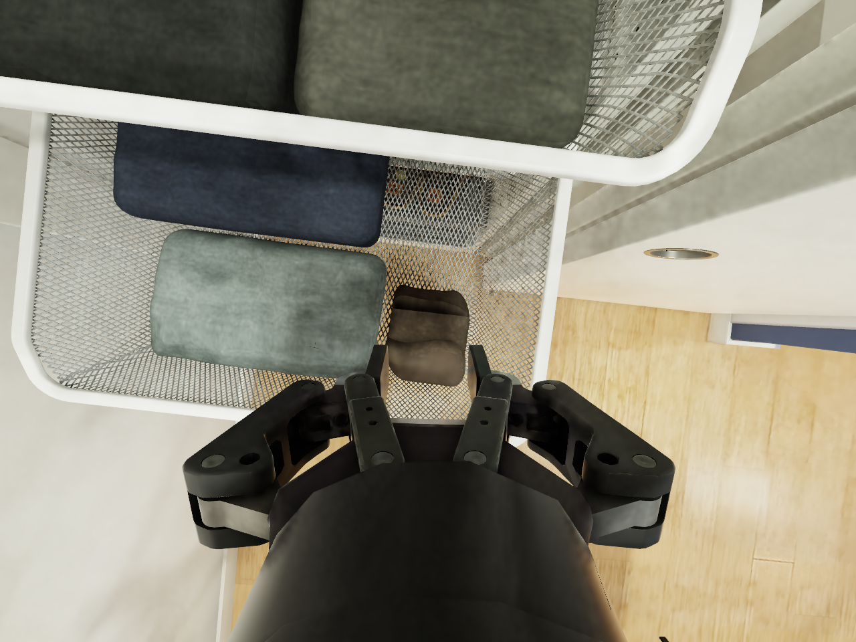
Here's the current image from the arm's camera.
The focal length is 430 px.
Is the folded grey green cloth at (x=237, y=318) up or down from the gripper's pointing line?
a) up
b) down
b
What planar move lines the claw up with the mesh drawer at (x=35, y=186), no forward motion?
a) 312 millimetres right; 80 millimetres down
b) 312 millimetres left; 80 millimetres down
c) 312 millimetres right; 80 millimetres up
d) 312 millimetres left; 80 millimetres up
d
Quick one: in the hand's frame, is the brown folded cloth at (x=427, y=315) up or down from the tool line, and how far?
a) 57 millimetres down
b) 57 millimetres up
a
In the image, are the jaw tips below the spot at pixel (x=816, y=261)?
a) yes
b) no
a
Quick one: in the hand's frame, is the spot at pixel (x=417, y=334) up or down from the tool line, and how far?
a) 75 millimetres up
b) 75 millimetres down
b
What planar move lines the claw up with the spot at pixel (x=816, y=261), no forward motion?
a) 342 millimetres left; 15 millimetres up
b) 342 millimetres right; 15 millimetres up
b
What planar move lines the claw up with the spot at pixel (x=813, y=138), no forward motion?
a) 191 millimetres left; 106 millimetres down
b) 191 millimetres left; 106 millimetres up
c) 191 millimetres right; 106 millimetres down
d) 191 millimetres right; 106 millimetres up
d
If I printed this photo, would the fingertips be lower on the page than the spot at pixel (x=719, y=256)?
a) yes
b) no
a
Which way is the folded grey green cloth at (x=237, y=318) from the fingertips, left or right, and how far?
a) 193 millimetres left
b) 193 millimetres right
a
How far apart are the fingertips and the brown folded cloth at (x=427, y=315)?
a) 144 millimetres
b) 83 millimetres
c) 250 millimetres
c
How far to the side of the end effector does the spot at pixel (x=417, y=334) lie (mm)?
11 millimetres left
